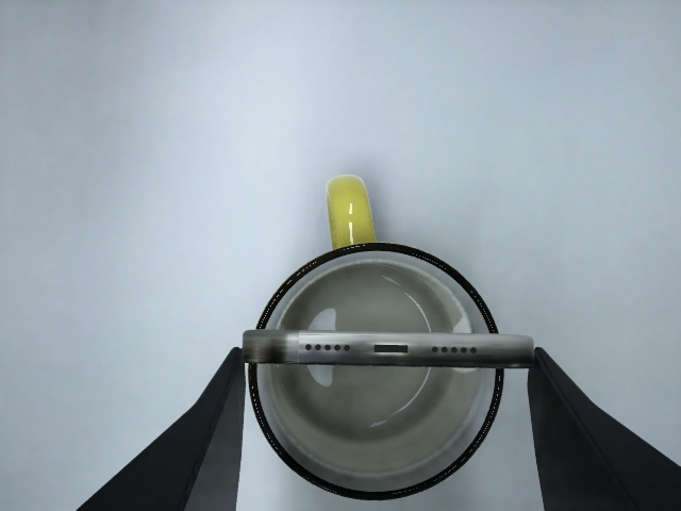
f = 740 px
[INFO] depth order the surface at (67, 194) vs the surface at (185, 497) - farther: the surface at (67, 194)
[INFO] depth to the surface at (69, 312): 0.361 m
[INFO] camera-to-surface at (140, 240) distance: 0.363 m
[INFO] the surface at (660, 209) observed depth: 0.372 m
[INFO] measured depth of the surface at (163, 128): 0.364 m
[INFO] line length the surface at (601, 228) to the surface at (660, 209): 0.031 m
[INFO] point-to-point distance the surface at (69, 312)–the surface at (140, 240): 0.049 m
